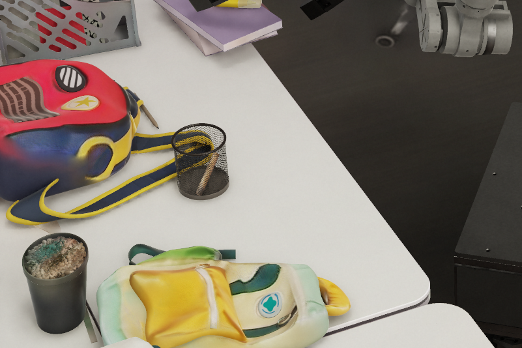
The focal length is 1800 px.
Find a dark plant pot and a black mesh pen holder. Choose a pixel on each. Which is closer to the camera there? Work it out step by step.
Dark plant pot: pixel (66, 289), depth ≈ 268.3 cm
Black mesh pen holder: pixel (216, 180), depth ≈ 302.1 cm
Comparison: 268.3 < 302.1
Answer: dark plant pot
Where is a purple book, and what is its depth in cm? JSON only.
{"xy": [227, 30], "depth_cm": 330.5}
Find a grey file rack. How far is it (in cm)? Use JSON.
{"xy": [126, 32], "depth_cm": 341.9}
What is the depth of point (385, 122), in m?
4.408
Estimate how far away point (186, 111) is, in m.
3.203
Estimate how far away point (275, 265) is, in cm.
277.3
